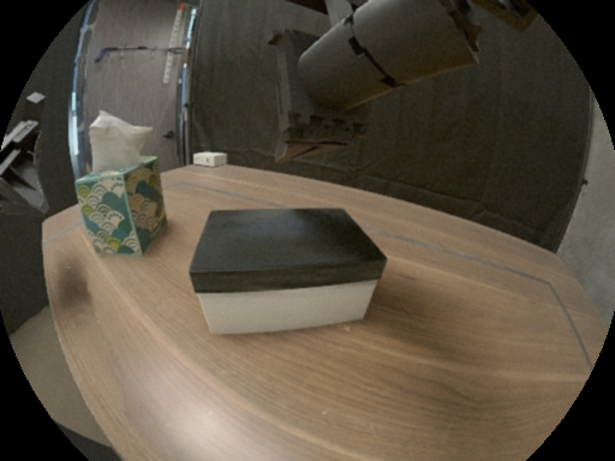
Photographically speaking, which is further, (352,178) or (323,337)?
(352,178)

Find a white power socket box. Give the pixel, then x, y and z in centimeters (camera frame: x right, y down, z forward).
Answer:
(202,160), at (-43.0, -28.7, 79.3)

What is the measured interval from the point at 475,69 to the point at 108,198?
844 mm

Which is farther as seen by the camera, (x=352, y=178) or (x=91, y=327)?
(x=352, y=178)

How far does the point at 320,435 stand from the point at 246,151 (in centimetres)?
83.3

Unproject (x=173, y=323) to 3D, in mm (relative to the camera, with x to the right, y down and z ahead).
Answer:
(-139, 97, 183)

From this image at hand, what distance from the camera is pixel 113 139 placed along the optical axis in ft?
0.657

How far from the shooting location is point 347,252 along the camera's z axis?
0.186 m

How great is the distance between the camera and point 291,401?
0.135 m

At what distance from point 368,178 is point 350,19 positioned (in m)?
0.579

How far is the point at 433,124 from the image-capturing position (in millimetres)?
482

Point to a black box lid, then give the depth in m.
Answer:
(238, 256), 0.167 m

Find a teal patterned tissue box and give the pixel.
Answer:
[125,193]

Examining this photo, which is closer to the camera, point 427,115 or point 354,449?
point 354,449

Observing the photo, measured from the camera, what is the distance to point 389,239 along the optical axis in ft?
1.266

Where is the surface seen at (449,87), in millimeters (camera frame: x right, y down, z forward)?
(386, -389, 414)

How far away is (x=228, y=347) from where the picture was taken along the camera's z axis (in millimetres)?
173

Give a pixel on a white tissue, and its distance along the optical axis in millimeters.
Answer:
(114, 133), 198 millimeters

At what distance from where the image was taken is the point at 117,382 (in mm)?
106

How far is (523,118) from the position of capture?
339 mm

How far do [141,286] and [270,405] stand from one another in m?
0.213
